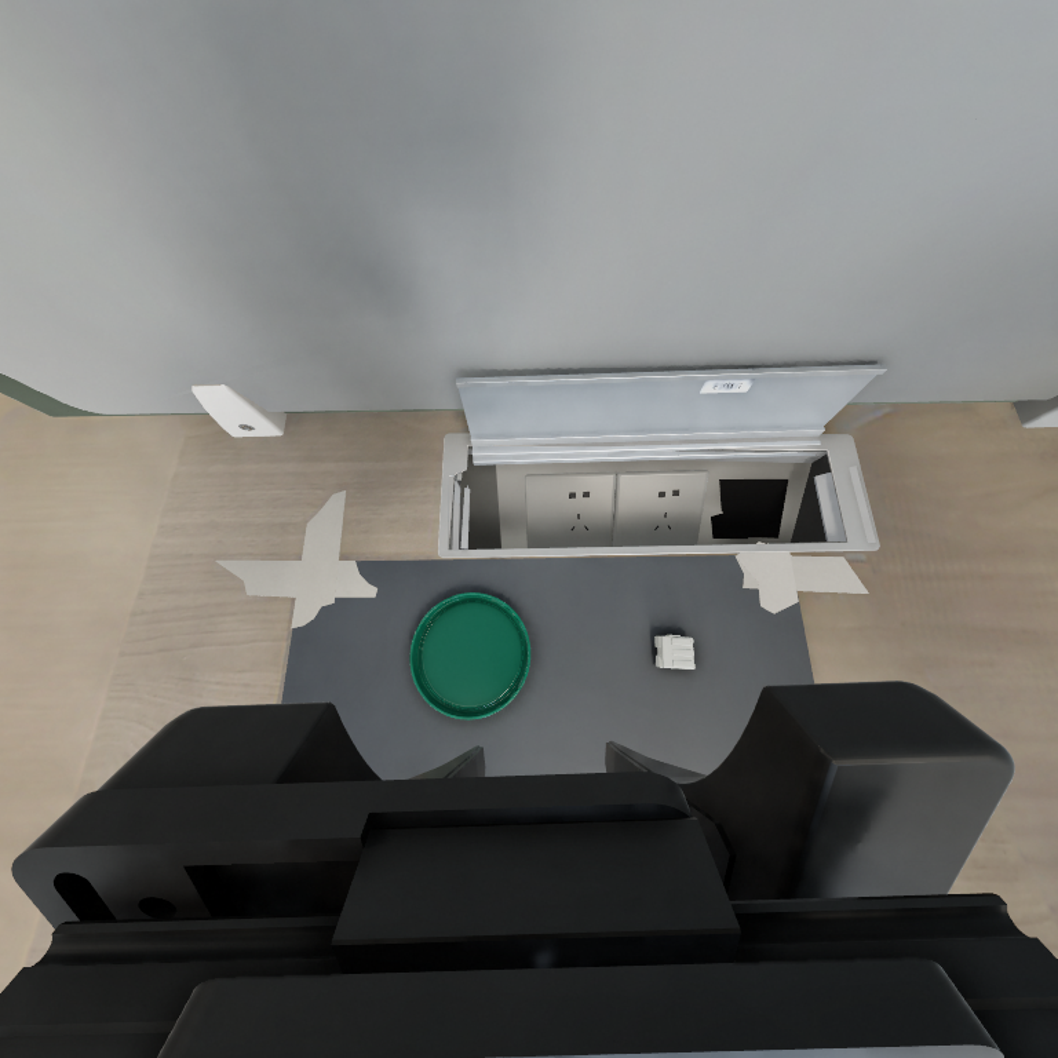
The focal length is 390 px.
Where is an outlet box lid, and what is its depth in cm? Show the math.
Location: (816, 398)
Edge pixels: (467, 422), (840, 410)
Apparent size = √((840 - 467)² + (422 - 410)²) = 373 px
Actual size ≈ 30.5 cm
Distance from the camera = focal length × actual size / apparent size = 390 × 30.5 / 373 = 31.9 cm
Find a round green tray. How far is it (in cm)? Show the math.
Location: (475, 628)
Edge pixels: (425, 700), (515, 611)
Apparent size = √((515 - 425)² + (700 - 611)²) = 127 px
Actual size ≈ 9.2 cm
Distance from the camera = focal length × actual size / apparent size = 390 × 9.2 / 127 = 28.3 cm
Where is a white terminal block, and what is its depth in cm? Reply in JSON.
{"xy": [677, 656], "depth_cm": 28.9}
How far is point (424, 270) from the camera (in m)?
0.212
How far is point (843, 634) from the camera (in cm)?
30.3
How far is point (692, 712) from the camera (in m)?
0.290
